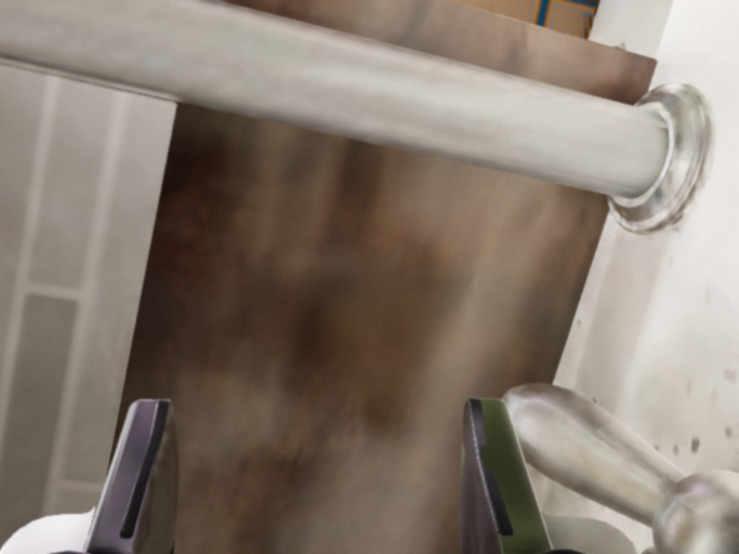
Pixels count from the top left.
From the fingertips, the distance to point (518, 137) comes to 12.9 cm.
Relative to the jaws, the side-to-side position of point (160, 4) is 3.8 cm to the left.
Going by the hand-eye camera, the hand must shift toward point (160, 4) up.
